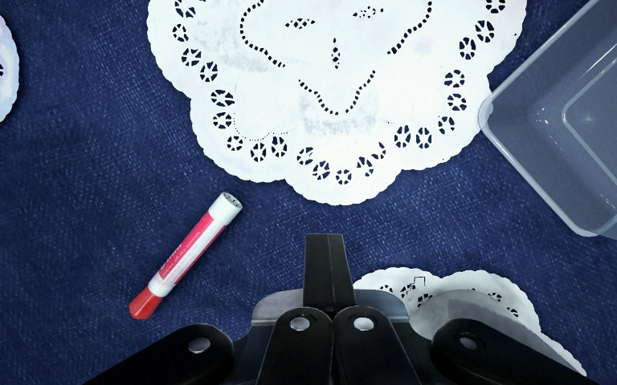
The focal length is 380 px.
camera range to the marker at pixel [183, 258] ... 10.9 inches
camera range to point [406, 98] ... 10.6 inches
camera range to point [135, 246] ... 11.5 inches
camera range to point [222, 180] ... 11.3 inches
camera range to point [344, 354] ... 2.6 inches
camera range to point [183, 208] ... 11.5 inches
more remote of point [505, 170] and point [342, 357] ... point [505, 170]
